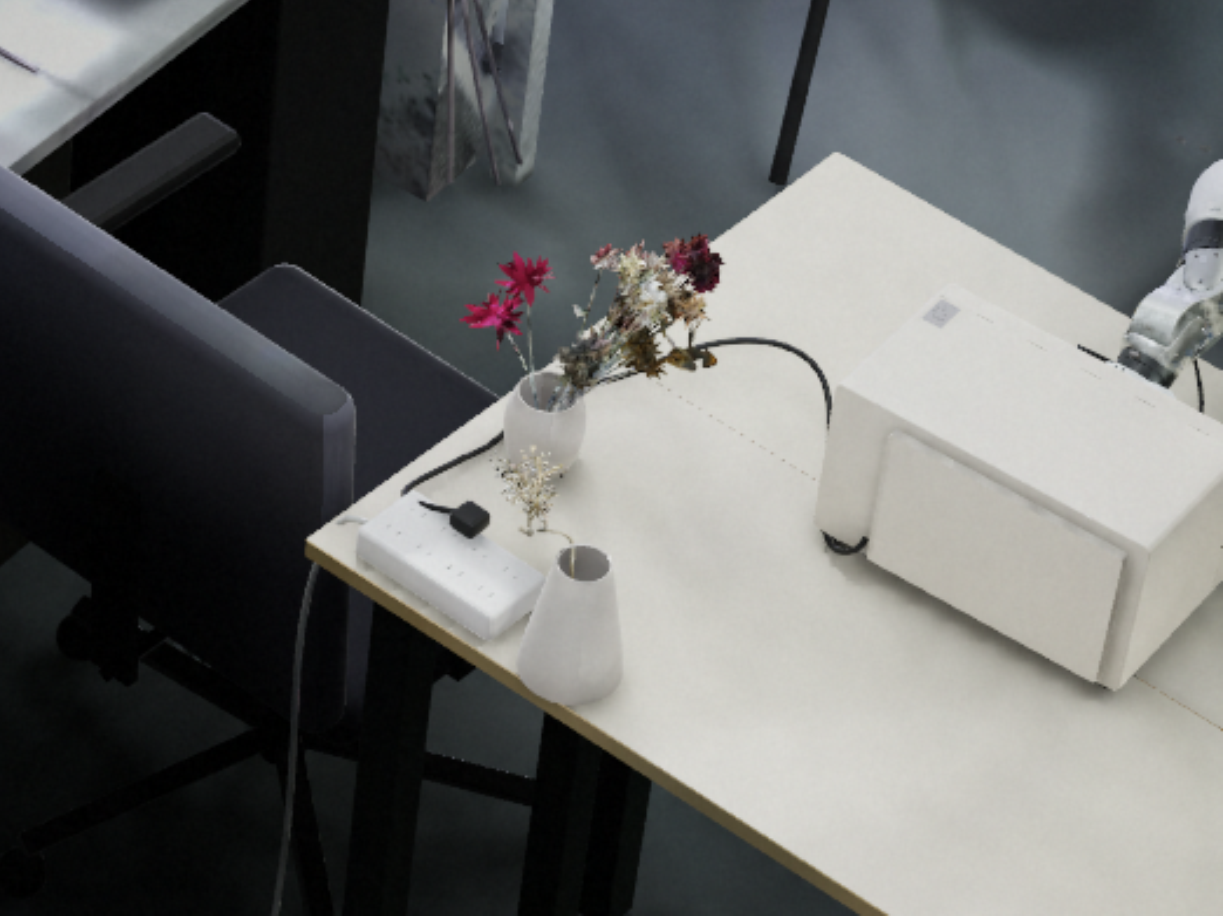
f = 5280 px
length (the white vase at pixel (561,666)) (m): 0.14
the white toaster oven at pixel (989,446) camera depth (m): 4.44
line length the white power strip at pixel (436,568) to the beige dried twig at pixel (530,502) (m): 0.10
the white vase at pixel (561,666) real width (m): 0.08
